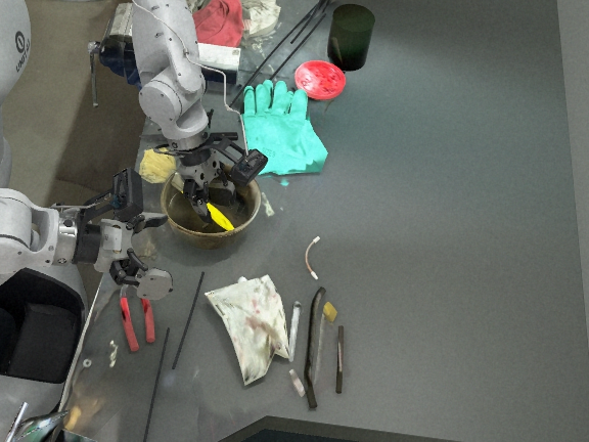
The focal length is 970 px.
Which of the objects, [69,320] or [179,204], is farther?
[69,320]

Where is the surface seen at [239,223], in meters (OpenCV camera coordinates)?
(-0.101, 0.005, 1.791)

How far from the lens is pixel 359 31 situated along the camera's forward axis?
6.602ft

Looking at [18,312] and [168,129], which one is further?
[18,312]

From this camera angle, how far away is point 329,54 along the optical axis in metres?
2.087

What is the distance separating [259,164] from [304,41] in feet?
1.854

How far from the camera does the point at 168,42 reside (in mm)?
1581

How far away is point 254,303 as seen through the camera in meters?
1.649

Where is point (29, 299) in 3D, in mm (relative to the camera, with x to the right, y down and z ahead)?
(-676, 199, 2444)

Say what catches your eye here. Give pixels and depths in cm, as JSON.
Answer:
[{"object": "stained cream rag", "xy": [235, 304], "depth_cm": 164.4}, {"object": "dark curved bar", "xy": [307, 359], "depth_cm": 161.7}, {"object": "red lid", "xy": [320, 82], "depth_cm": 206.0}, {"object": "green rubber glove", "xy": [267, 128], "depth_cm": 193.9}, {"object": "dirty cream rag", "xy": [264, 19], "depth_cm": 211.9}, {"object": "dark can", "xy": [357, 19], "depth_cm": 203.4}]

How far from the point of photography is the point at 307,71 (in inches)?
81.80

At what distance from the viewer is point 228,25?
2.091 meters

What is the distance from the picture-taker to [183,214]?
1789 mm

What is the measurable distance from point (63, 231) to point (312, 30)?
39.78 inches

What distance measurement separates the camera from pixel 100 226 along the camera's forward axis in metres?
1.374

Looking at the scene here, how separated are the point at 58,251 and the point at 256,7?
3.216 feet

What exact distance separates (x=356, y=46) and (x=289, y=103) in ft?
0.639

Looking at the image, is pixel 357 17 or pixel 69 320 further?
pixel 69 320
